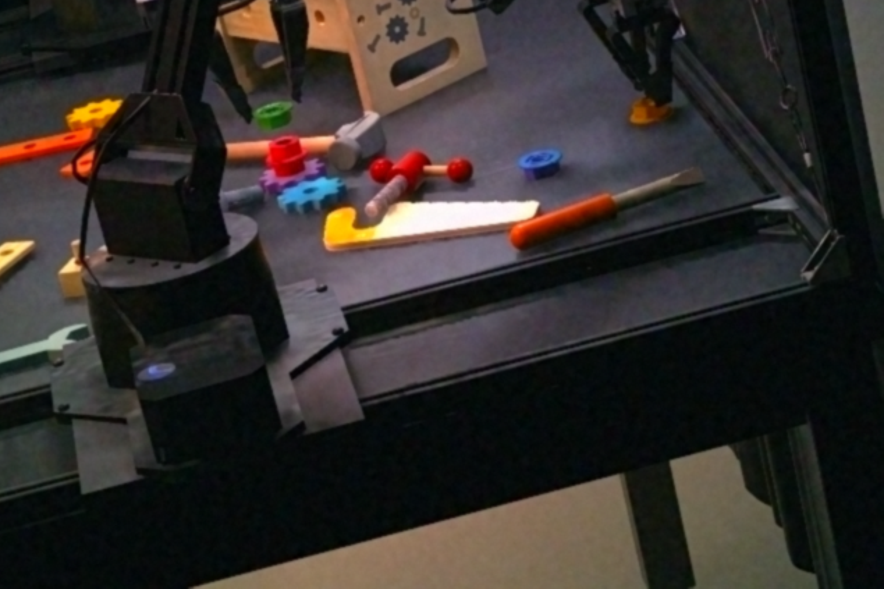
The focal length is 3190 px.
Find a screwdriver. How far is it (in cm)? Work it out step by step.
Pixel: (536, 229)
Edge pixels: (511, 241), (703, 174)
Span in the image = √((703 − 511)² + (241 − 174)²) = 203 px
Physical span ≈ 15.5 cm
Distance = focal length × physical span / span in the image = 3190 × 15.5 / 203 = 243.6 cm
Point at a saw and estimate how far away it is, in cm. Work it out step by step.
Pixel: (337, 236)
Edge pixels: (325, 230), (539, 210)
Span in the image = √((539 − 325)² + (230 − 210)²) = 215 px
Physical span ≈ 16.9 cm
Distance = focal length × physical span / span in the image = 3190 × 16.9 / 215 = 250.7 cm
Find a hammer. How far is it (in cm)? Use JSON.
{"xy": [352, 138], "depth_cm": 253.8}
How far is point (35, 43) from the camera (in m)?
3.01
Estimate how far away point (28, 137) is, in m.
2.83
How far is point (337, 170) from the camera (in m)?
2.55
